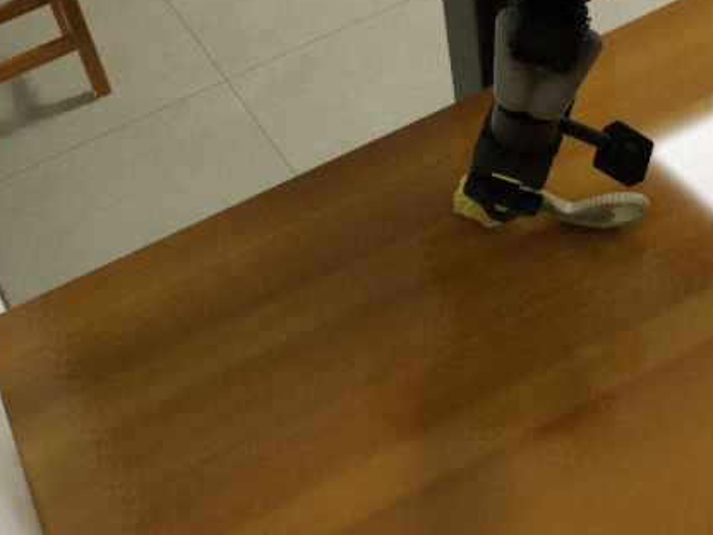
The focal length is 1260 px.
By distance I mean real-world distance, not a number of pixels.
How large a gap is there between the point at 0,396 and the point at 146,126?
4.808 feet

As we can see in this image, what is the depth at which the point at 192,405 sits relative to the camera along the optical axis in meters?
1.148

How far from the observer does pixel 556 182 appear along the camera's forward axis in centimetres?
126.4

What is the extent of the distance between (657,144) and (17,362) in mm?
667

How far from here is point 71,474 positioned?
1117 millimetres

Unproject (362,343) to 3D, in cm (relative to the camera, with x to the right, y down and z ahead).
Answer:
(0.5, 7.0, 116.6)

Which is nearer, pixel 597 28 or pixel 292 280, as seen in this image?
pixel 292 280

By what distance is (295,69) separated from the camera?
8.659ft

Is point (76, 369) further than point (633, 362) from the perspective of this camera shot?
Yes

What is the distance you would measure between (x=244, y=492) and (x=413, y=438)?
15.2cm

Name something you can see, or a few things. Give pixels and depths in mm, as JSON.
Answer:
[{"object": "white handled utensil", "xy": [597, 210], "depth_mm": 1205}]

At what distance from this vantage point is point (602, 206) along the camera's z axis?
1191 mm

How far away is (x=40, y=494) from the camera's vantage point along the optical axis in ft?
3.634

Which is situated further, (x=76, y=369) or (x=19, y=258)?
(x=19, y=258)

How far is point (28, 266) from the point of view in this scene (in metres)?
2.370

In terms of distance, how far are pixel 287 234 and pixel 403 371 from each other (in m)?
0.216

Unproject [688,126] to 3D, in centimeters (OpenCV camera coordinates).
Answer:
(33.6, -14.3, 128.9)

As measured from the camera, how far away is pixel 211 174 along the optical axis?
246.4 centimetres
